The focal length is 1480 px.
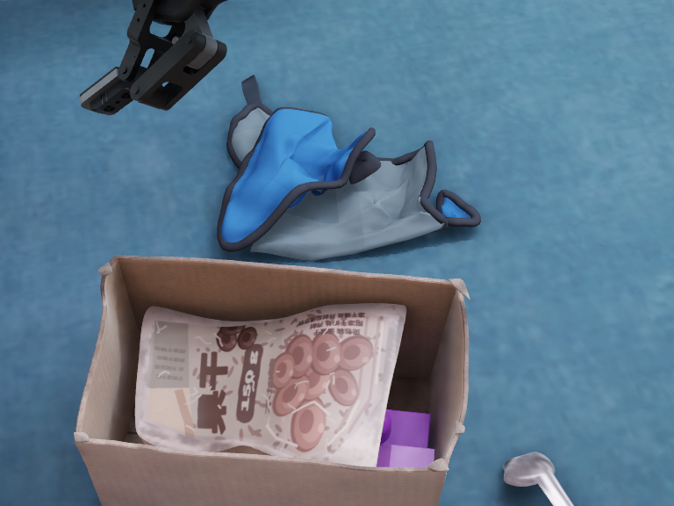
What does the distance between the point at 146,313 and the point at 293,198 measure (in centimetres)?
16.5

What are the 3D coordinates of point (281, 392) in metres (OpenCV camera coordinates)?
(-0.037, 0.093, 0.993)

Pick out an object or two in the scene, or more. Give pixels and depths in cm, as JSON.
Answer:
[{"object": "silver spoon", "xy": [533, 465], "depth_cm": 104.4}]

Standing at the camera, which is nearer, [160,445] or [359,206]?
[160,445]

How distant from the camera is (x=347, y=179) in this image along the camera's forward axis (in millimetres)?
1171

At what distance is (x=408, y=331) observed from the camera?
3.429 ft

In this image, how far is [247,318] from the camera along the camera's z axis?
3.458 feet

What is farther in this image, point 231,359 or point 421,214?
point 421,214

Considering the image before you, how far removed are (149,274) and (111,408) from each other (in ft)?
0.314

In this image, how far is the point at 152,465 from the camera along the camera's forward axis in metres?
0.947

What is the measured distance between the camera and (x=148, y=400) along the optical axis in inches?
39.73

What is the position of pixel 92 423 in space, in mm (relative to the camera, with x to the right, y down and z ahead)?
(-159, 111, 964)

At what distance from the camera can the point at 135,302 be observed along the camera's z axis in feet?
3.447

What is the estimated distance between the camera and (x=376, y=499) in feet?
3.146

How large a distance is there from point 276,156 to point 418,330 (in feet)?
0.698

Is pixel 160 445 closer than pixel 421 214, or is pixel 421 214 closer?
pixel 160 445

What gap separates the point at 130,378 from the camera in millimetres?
1078

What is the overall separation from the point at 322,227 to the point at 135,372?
0.191m
